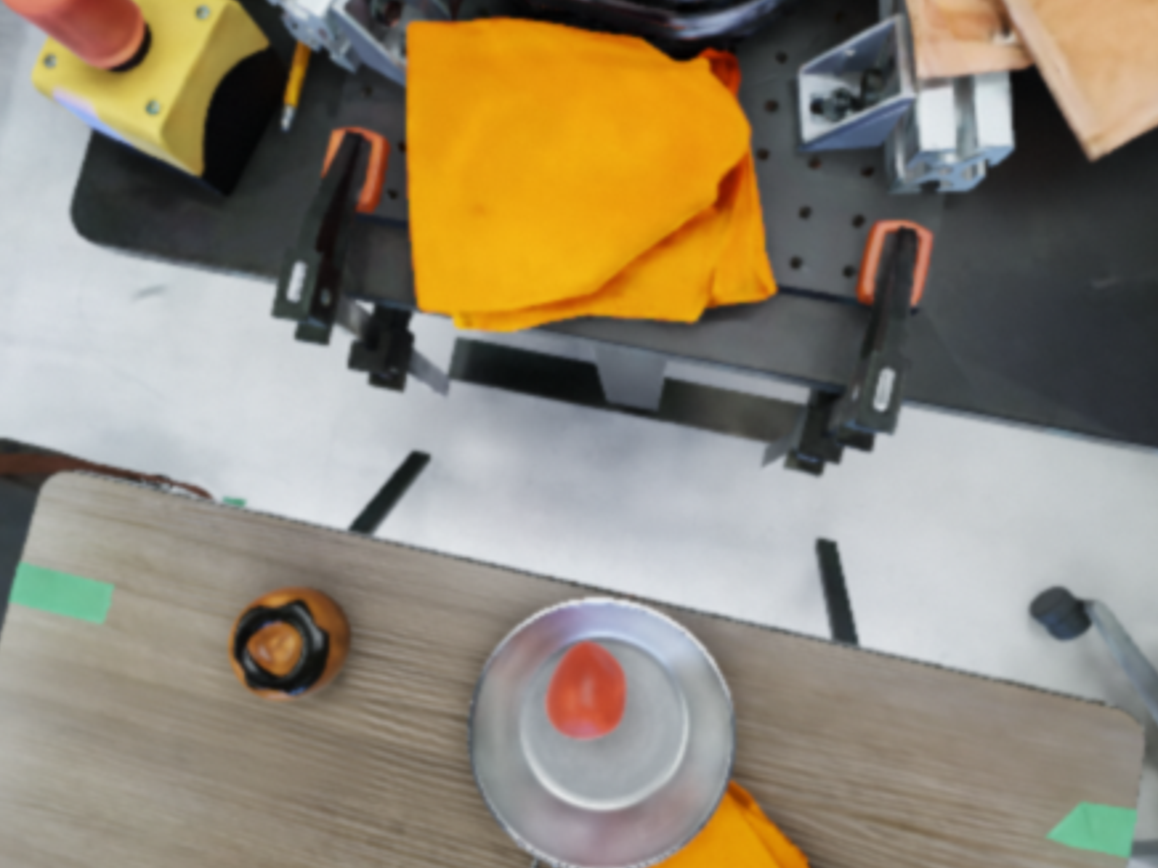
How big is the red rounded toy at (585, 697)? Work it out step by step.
Actual size: about 4.6 cm
Edge pixels: (585, 643), (585, 739)
Size in pixels = 739 - 643 = 96 px
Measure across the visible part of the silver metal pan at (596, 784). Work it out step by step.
Actual size: about 12.3 cm
Edge pixels: (489, 808), (730, 778)
Size in pixels = sqrt((730 - 489)^2 + (808 - 778)^2) = 243 px
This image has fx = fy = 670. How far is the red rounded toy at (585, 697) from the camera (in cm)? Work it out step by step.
Depth = focal length * actual size / size in pixels = 670 * 4.6 / 96 = 32.1 cm
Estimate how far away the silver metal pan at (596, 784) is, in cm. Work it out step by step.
Depth = focal length * actual size / size in pixels = 670 * 12.3 / 243 = 33.9 cm
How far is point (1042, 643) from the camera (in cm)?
99.8
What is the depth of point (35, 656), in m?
0.385
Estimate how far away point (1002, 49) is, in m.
0.277
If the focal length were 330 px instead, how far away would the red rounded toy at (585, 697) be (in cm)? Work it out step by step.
Depth = focal length * actual size / size in pixels = 330 * 4.6 / 96 = 15.8 cm
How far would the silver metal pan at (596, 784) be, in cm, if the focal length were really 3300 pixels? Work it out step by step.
Depth = focal length * actual size / size in pixels = 3300 * 12.3 / 243 = 167.0 cm
